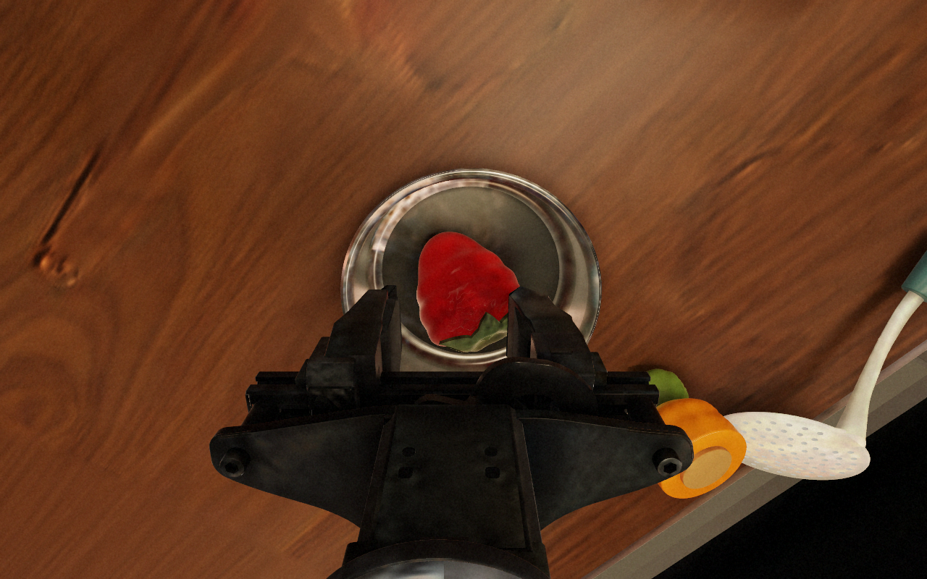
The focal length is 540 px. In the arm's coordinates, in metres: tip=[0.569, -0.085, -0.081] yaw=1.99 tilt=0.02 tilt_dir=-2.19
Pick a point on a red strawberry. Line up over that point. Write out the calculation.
Red strawberry: pixel (453, 266)
Where the gripper would land: (456, 308)
Gap right in the image: about -0.001 m
Gap up in the image: about 0.012 m
Image right, in the arm's axes = (cos(yaw), sin(yaw)) = (cos(1.99), sin(1.99)) = (-0.407, 0.913)
Image up, in the arm's axes = (-sin(yaw), cos(yaw)) = (-0.913, -0.407)
Move = gap right * image right + gap up * image up = -0.001 * (-0.407, 0.913) + 0.012 * (-0.913, -0.407) = (-0.011, -0.006) m
Target = tip + move = (0.569, -0.085) + (-0.011, -0.006) = (0.558, -0.091) m
Distance to move = sqrt((-0.011)^2 + (-0.006)^2) = 0.013 m
Lined up before the move (within 0.02 m)? 0.013 < 0.02, so yes
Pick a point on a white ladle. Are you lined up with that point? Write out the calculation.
White ladle: pixel (764, 440)
Where the gripper would land: (456, 308)
Gap right in the image: about 0.130 m
Gap up in the image: about -0.070 m
Image right, in the arm's axes = (cos(yaw), sin(yaw)) = (cos(1.99), sin(1.99)) = (-0.407, 0.913)
Image up, in the arm's axes = (-sin(yaw), cos(yaw)) = (-0.913, -0.407)
Move = gap right * image right + gap up * image up = 0.130 * (-0.407, 0.913) + (-0.070) * (-0.913, -0.407) = (0.011, 0.147) m
Target = tip + move = (0.569, -0.085) + (0.011, 0.147) = (0.580, 0.062) m
Distance to move = sqrt(0.011^2 + 0.147^2) = 0.147 m
Lined up (within 0.02 m)? 0.147 >= 0.02, so no
